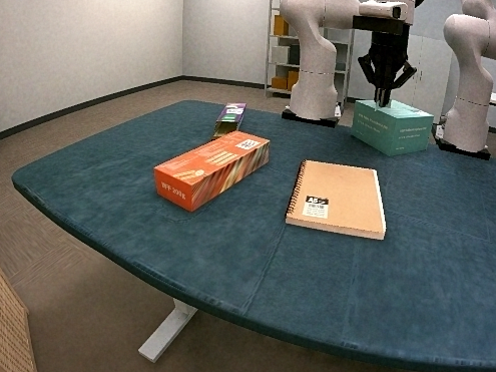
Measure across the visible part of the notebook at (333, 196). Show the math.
Actual span ≈ 15.5 cm
Opposite edges: (293, 190), (382, 205)
Apparent span = √((382 - 293)² + (205 - 190)²) = 90 px
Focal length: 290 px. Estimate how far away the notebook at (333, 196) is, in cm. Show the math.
Depth = focal length × actual span / apparent span = 290 × 15.5 / 90 = 49.9 cm
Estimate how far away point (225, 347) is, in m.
0.861
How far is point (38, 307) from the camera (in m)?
0.824
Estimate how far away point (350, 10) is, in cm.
74.6
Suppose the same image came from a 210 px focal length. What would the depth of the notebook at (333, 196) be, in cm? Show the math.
Depth = focal length × actual span / apparent span = 210 × 15.5 / 90 = 36.2 cm
